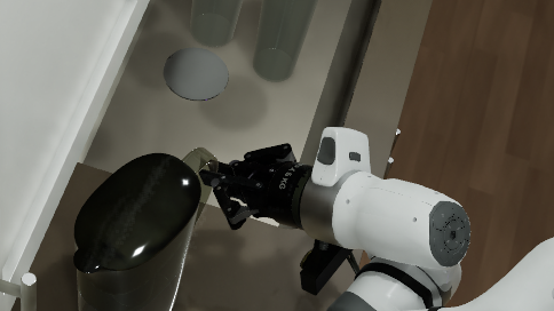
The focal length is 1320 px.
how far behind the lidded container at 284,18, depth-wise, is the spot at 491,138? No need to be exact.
1.0 meters
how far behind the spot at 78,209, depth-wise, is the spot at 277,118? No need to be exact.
0.4 meters
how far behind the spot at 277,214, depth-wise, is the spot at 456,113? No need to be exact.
1.6 meters
